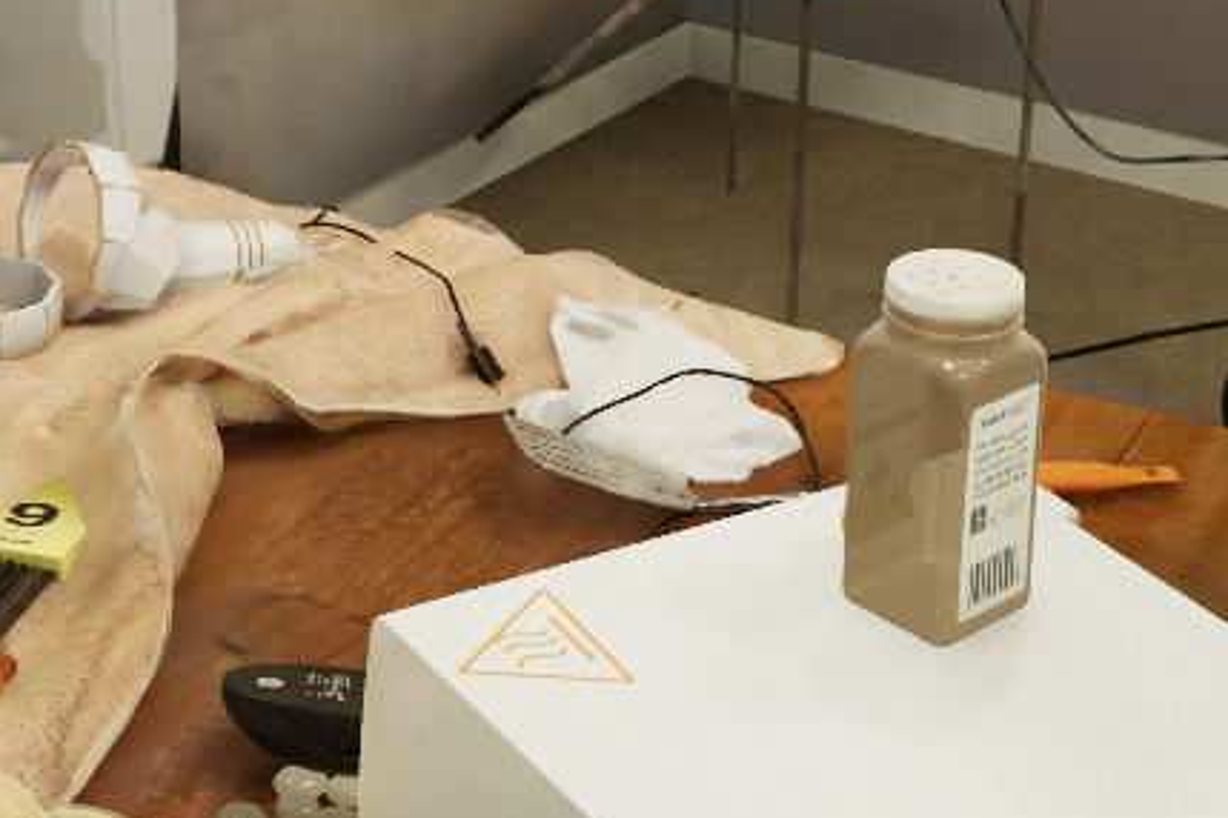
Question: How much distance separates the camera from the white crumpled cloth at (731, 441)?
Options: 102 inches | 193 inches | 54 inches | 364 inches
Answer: 54 inches

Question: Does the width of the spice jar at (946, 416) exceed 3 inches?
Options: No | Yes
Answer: No

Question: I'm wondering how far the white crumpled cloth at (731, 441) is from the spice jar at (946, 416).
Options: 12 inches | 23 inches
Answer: 23 inches

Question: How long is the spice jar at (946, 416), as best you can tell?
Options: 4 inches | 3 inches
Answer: 4 inches

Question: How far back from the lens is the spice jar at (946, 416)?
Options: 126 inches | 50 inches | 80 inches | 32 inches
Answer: 32 inches

